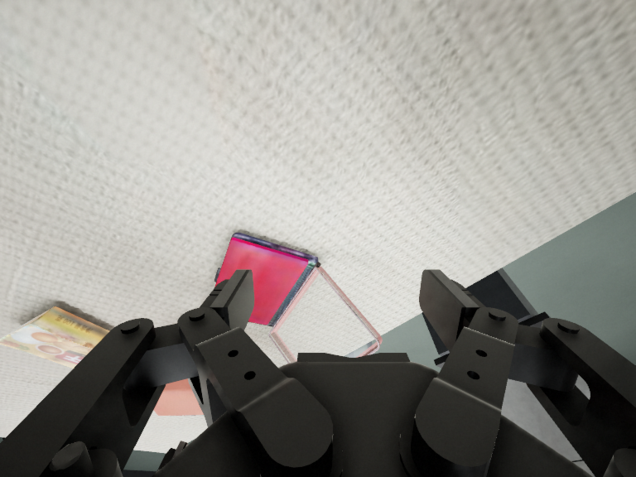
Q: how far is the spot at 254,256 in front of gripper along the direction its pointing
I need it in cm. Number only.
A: 9.1
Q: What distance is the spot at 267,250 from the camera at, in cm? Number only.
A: 23.1
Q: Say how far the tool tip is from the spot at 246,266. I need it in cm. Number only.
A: 12.6
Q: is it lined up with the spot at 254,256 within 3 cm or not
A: no
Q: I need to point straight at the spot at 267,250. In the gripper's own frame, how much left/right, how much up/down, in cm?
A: 5.3 to the left, then 1.5 down
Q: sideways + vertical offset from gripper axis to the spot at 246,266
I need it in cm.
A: 7.5 to the left, then 3.3 down
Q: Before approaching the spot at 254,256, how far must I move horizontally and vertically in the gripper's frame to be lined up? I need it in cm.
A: 6.6 to the left, then 2.1 down
